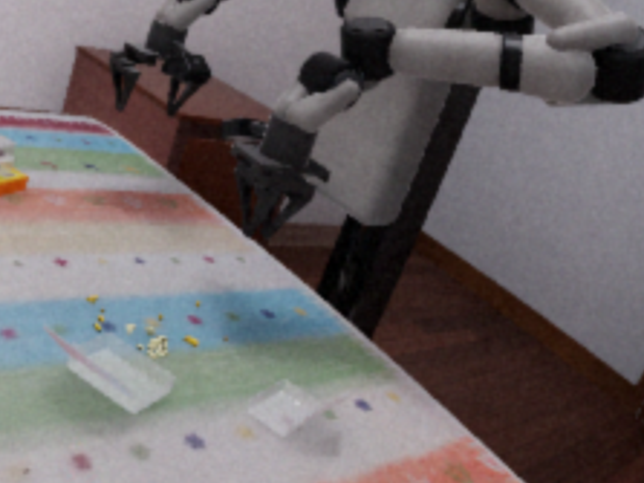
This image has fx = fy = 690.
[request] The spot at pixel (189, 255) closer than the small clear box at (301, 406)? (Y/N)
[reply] N
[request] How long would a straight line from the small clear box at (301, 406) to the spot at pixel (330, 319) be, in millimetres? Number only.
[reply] 242
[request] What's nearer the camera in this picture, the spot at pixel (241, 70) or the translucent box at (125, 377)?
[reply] translucent box at (125, 377)
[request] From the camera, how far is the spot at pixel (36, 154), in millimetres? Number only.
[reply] 1144
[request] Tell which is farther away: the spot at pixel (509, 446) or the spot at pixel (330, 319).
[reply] spot at pixel (509, 446)
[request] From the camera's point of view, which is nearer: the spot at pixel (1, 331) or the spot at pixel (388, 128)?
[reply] spot at pixel (1, 331)
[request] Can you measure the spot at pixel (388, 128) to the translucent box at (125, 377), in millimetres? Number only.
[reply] 581
